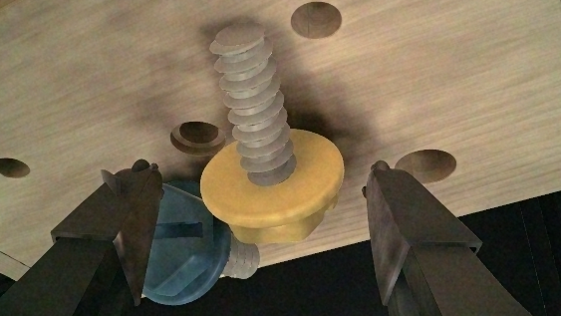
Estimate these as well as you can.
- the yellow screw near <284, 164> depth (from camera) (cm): 15.2
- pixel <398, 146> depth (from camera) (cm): 17.6
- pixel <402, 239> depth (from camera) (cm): 13.2
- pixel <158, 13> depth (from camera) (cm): 13.9
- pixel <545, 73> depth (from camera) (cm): 15.4
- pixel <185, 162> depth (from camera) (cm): 18.2
